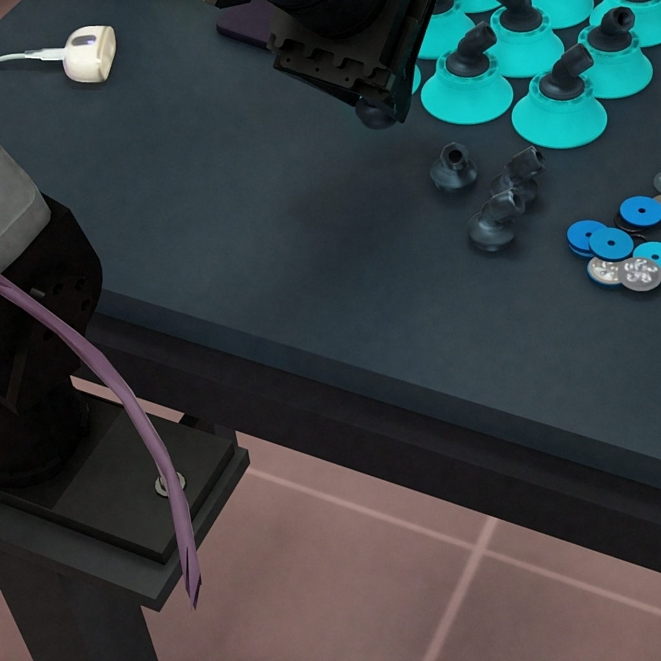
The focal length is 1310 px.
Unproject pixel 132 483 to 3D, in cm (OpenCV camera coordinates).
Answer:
(-9.9, 7.7, 65.9)

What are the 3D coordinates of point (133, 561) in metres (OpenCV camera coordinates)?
(-0.096, 0.113, 0.640)

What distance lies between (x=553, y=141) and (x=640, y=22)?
13.4 cm

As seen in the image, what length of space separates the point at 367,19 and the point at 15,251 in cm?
25.9

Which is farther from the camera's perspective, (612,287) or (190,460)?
(612,287)

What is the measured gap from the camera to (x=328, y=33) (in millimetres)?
730

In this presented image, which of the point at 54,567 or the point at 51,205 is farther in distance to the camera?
the point at 54,567

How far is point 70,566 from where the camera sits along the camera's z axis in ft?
2.10

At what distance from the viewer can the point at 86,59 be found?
36.40 inches

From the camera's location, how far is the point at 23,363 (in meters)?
0.60

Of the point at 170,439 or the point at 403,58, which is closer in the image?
the point at 170,439

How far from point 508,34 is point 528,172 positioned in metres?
0.15

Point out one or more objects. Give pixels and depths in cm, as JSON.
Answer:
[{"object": "silver disc", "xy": [632, 276], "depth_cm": 76.3}, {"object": "dark grey angled fitting", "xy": [455, 181], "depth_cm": 82.5}, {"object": "blue washer", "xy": [627, 208], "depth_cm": 80.5}]

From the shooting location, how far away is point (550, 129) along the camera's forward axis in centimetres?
85.6

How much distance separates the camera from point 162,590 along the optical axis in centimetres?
63.0

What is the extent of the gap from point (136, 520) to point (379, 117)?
31.4 centimetres

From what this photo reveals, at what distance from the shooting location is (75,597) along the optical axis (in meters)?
0.74

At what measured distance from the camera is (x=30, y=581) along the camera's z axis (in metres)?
0.74
